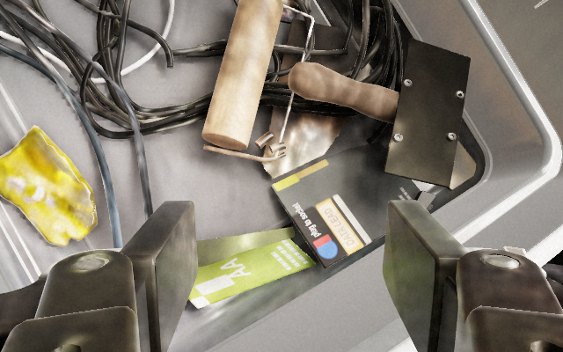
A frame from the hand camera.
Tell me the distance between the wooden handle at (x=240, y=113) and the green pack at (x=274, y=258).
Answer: 106 millimetres
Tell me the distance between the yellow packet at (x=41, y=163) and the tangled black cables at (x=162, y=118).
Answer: 87 millimetres
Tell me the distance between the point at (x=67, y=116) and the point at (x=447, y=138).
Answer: 268 millimetres
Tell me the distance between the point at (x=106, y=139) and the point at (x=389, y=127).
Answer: 219 millimetres
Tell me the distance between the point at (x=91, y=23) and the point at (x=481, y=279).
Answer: 358 millimetres
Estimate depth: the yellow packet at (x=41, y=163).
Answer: 316 millimetres
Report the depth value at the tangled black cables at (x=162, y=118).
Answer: 339 millimetres
